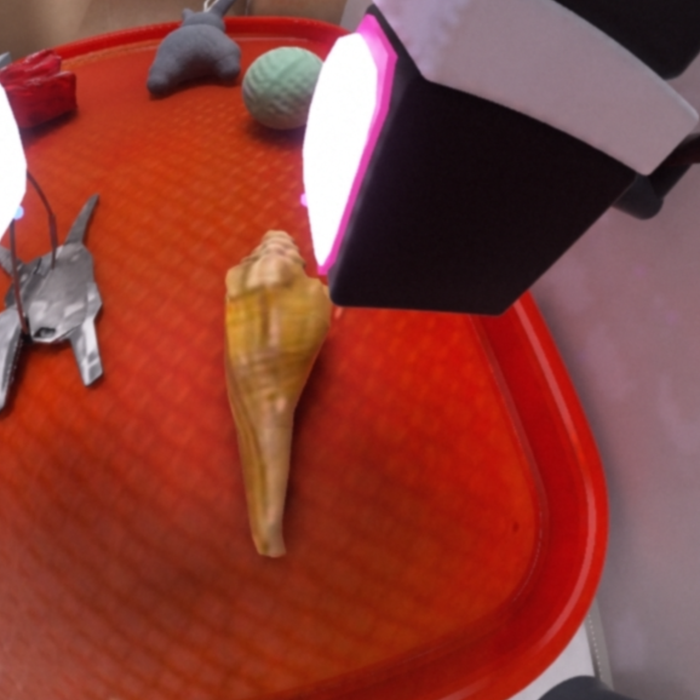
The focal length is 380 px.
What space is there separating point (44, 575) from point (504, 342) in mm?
160

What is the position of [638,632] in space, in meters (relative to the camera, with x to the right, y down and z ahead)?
(0.098, 0.096, 0.077)

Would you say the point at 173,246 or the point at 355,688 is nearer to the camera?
the point at 355,688

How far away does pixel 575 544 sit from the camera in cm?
8.8

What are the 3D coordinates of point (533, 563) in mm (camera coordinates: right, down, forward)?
(57, 66, 96)

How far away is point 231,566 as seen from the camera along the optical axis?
8.3 cm

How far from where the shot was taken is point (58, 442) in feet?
0.28

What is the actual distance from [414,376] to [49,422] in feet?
0.38

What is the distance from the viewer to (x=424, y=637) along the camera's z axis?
8.1 centimetres

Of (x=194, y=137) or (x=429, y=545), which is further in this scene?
(x=194, y=137)

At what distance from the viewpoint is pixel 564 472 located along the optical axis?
0.10m

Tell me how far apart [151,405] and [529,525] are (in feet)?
0.39

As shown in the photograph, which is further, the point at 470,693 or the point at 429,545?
the point at 429,545

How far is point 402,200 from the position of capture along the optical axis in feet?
0.10

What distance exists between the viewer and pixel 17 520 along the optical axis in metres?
0.07

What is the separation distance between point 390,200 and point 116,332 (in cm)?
10.5

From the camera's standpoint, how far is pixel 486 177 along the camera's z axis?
29 mm

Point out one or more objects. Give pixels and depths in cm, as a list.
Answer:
- silver metallic trinket (53, 307): 9.7 cm
- yellow brown seashell (282, 339): 8.5 cm
- gray plush bunny (176, 55): 15.3 cm
